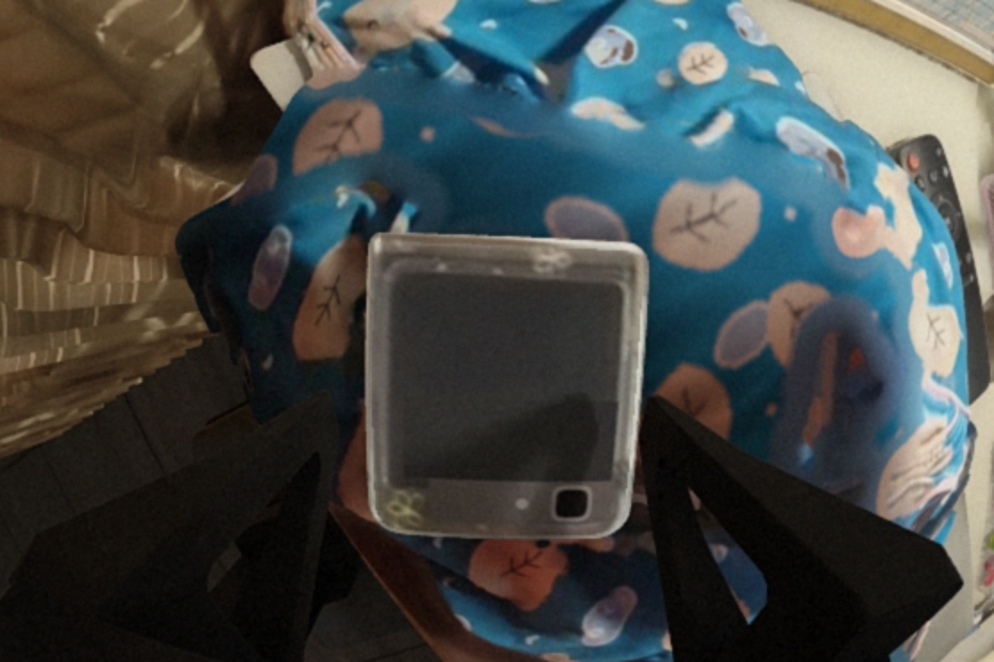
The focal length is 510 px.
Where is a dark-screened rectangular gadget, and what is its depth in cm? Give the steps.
Position in the image: (449, 376)
Endpoints: (366, 382), (641, 393)
Size in pixels = sqrt((641 - 366)**2 + (393 - 382)**2) = 275 px
True size ~ 7.5 cm
Distance = focal length * true size / size in pixels = 510 * 7.5 / 275 = 13.9 cm
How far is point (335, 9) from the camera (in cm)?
16.7
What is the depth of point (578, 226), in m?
0.15
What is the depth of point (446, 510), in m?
0.13
